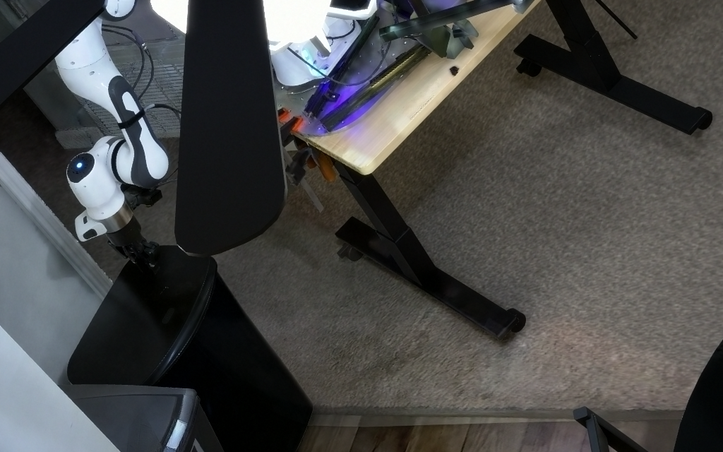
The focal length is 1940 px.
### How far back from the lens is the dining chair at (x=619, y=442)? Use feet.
10.9 ft

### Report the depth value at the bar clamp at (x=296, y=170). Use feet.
14.3 ft

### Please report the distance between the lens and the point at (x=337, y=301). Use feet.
16.6 ft

